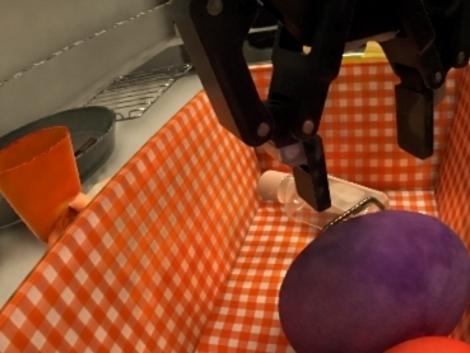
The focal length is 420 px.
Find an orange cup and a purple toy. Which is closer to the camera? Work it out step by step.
Orange cup: pixel (31, 182), depth ≈ 27.5 cm
Purple toy: pixel (327, 287), depth ≈ 14.4 cm
Depths: 14.4 < 27.5
Answer: purple toy
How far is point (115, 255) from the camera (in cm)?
16.1
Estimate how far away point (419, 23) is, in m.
0.158
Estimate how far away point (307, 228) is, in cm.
27.4
